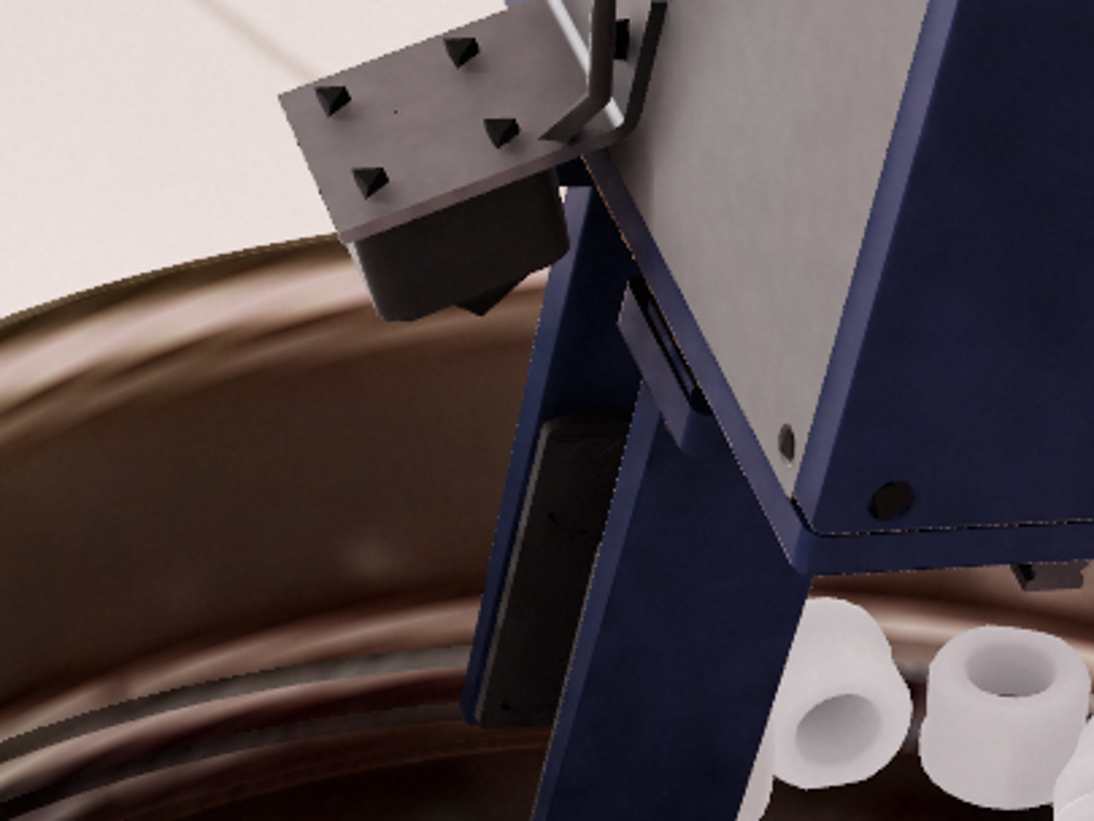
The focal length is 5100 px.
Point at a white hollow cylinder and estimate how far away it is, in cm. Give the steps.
Pixel: (992, 663)
Opposite edges: (991, 807), (1017, 629)
Apparent size = sqrt((1017 - 991)**2 + (807 - 629)**2) = 180 px
Actual size ~ 2.6 cm
Depth = focal length * actual size / apparent size = 5100 * 2.6 / 180 = 73.7 cm
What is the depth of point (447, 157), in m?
0.580
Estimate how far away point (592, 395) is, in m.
0.639
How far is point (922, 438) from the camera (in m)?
0.535
